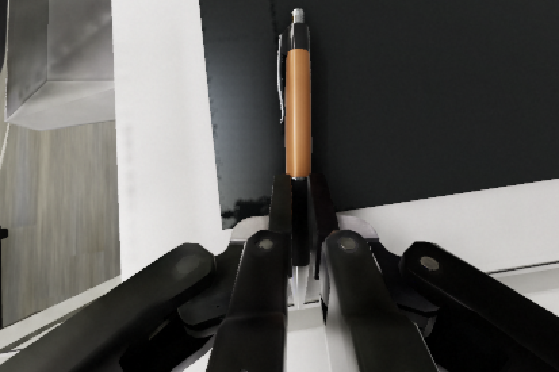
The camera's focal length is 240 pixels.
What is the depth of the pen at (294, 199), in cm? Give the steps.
Actual size ≈ 13.8 cm
Opposite edges: (294, 9), (294, 304)
Apparent size = 304 - 9 = 295 px
Depth = focal length * actual size / apparent size = 240 * 13.8 / 295 = 11.2 cm
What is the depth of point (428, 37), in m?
0.14
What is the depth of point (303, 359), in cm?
12.2
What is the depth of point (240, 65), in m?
0.13
